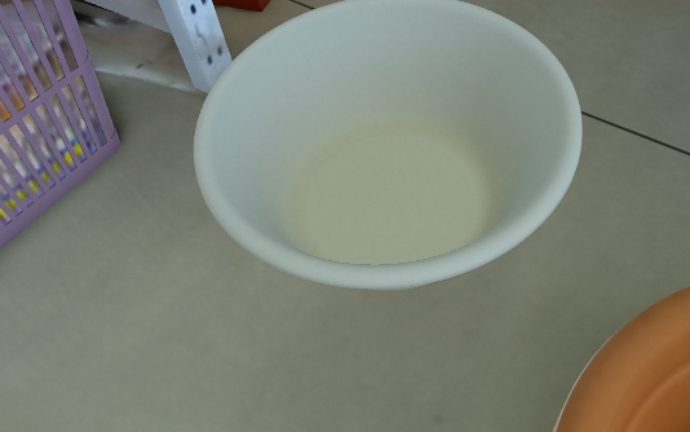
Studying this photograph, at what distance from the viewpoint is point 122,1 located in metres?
0.675

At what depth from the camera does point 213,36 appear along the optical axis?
0.655 meters

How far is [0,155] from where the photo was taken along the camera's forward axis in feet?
1.811

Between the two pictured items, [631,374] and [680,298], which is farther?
[680,298]

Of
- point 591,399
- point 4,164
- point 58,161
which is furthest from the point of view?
point 58,161

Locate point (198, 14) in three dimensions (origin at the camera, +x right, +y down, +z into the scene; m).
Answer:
(-0.140, -0.192, 0.625)

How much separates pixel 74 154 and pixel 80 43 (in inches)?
4.35

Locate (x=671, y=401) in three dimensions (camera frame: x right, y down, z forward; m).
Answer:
(0.187, 0.106, 0.367)

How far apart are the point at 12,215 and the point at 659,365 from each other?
1.777 feet

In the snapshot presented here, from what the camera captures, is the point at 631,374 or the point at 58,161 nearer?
the point at 631,374

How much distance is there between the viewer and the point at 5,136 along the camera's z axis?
1.791 feet

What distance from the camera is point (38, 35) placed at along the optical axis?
0.528m

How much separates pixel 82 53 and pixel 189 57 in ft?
0.393

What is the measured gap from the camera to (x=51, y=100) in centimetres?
57.2

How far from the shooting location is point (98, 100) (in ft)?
1.998

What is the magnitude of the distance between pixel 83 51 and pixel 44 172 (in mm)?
123

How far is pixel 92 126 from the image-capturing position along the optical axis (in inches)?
24.30

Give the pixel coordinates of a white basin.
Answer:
(397,93)
